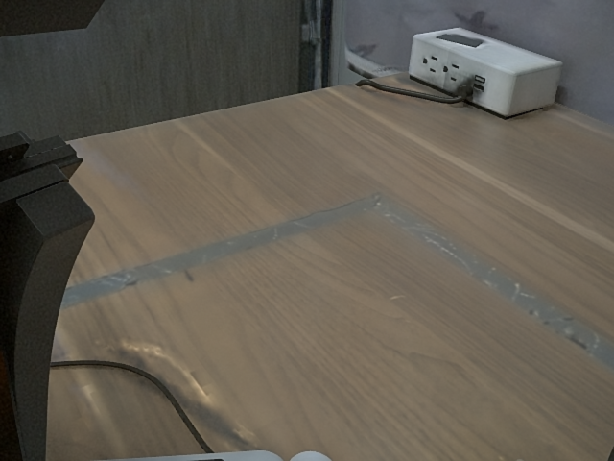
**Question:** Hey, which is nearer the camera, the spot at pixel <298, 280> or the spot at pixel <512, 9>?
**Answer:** The spot at pixel <298, 280> sits closer.

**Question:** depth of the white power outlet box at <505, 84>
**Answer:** I'd say 637 millimetres.

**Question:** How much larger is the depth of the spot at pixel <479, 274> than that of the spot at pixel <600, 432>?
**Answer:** My estimate is 109 millimetres.

